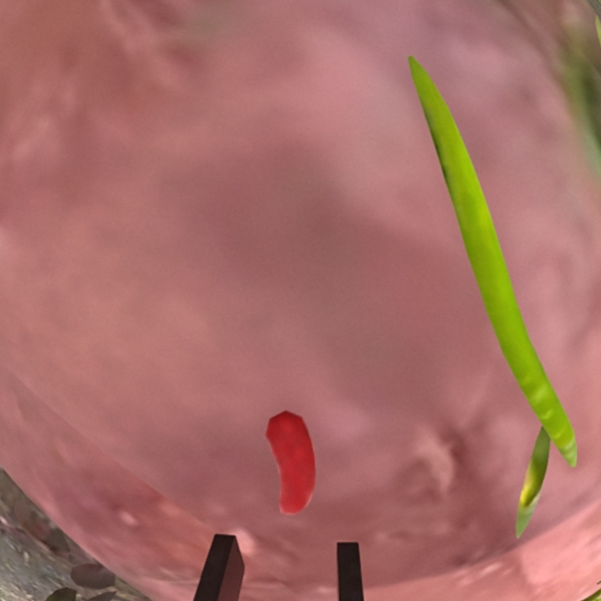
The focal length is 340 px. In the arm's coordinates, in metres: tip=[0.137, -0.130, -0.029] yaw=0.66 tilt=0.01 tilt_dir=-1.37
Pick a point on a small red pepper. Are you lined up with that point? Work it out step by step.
Small red pepper: at (285, 434)
Where the gripper would land: (296, 485)
Offset right in the picture: about -0.003 m
Offset up in the picture: about 0.024 m
Picture right, in the arm's axes = (cos(yaw), sin(yaw)) = (cos(0.66), sin(0.66)) = (0.790, 0.613)
Picture up, in the arm's axes = (-sin(yaw), cos(yaw)) = (-0.613, 0.790)
Move = offset right * picture right + offset up * picture up = -0.003 * (0.790, 0.613) + 0.024 * (-0.613, 0.790) = (-0.017, 0.017) m
New position = tip + move = (0.137, -0.130) + (-0.017, 0.017) = (0.120, -0.113) m
Distance to move = sqrt((-0.017)^2 + 0.017^2) = 0.024 m
Lined up (within 0.02 m)? 0.024 >= 0.02, so no
